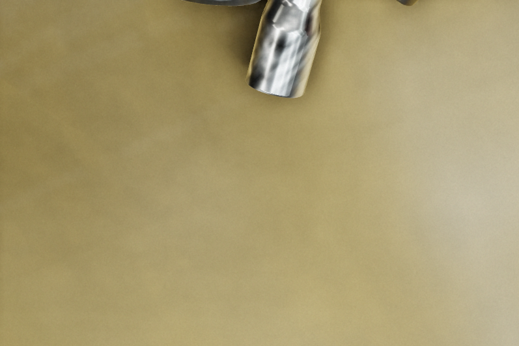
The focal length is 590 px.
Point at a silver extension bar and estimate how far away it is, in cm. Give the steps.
Location: (279, 74)
Opposite edges: (256, 37), (315, 52)
Size in pixels = √((315 − 256)² + (52 − 37)²) = 61 px
Actual size ≈ 1.2 cm
Distance = focal length × actual size / size in pixels = 590 × 1.2 / 61 = 11.6 cm
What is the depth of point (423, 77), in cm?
12.3
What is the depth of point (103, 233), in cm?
14.0
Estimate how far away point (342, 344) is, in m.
0.153
